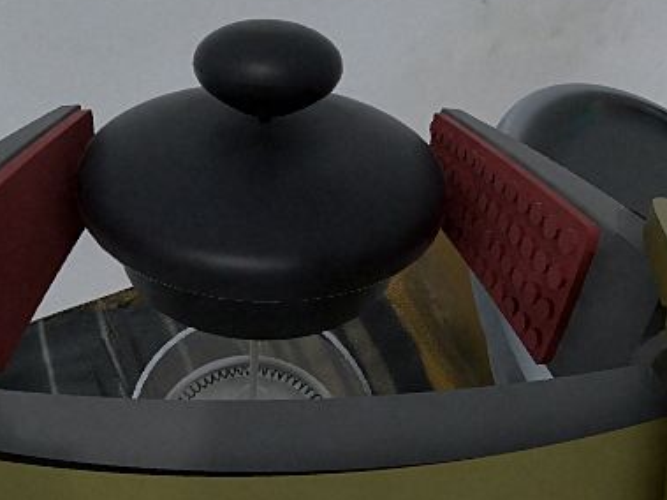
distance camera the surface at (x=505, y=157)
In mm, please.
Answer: About 75 mm
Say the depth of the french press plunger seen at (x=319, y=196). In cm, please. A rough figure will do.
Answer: About 7 cm
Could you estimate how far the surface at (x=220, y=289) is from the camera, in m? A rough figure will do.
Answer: About 0.06 m
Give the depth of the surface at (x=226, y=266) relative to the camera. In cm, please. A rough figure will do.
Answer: About 6 cm
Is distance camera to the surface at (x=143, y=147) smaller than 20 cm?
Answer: Yes
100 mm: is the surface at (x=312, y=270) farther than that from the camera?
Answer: No
